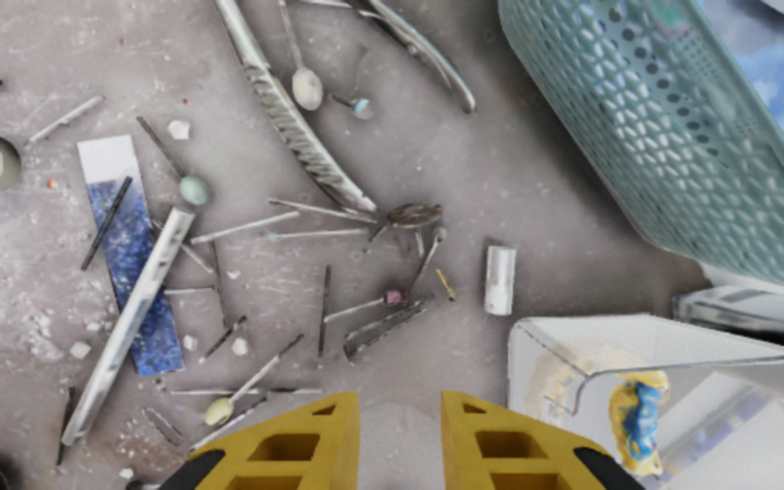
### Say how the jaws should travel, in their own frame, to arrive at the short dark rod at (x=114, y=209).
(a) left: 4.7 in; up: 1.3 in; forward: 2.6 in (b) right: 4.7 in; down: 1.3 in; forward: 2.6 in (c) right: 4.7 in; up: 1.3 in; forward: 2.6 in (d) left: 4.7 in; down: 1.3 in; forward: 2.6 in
a

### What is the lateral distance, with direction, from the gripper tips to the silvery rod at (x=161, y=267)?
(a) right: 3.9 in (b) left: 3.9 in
b

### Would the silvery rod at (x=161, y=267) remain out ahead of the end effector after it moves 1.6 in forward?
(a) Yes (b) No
a

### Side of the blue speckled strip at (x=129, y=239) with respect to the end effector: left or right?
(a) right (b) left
b

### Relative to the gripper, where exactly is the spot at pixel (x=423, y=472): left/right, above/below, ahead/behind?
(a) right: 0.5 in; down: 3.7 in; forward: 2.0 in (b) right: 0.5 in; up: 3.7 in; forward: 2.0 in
a

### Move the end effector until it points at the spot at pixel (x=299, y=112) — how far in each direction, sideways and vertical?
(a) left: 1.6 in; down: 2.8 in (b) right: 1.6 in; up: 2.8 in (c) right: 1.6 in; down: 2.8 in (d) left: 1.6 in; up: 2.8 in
d

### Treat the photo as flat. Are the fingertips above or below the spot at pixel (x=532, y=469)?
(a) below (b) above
b

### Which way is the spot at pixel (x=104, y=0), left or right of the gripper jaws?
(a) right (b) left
b

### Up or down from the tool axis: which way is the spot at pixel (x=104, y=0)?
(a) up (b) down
a

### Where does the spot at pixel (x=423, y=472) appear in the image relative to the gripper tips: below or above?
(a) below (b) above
a

